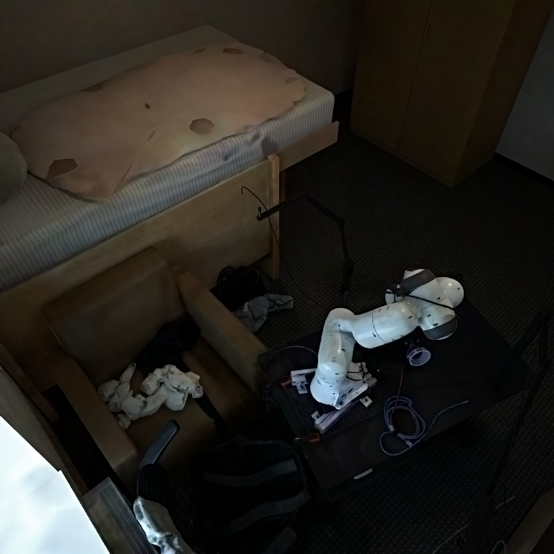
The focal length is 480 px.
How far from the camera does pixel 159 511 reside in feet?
5.042

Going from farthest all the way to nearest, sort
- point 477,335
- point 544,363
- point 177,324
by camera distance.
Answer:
point 177,324
point 477,335
point 544,363

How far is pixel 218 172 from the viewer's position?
2312 mm

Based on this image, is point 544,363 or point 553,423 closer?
point 544,363

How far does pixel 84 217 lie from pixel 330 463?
136.9cm

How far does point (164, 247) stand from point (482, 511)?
1.783 m

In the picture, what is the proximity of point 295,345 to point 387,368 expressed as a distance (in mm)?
393

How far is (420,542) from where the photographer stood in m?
2.174

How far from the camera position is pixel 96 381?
2.221m

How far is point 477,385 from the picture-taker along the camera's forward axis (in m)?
1.937

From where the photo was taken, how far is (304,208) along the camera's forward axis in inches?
143.49

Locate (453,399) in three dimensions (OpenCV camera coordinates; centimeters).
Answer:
(70.1, 48.6, 189.8)

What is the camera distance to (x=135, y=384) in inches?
88.91

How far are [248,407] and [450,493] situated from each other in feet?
3.495

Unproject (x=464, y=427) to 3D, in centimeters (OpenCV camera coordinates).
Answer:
(95.6, 76.8, 244.0)

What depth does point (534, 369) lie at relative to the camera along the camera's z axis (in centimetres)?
274.7

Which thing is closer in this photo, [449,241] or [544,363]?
[544,363]

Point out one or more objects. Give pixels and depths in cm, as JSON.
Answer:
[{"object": "white cloth", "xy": [172, 397], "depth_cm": 214.0}, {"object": "grey strap", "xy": [245, 521], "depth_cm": 176.7}, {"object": "toy", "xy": [416, 357], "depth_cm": 197.7}, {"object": "black bag", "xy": [223, 508], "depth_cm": 182.0}]
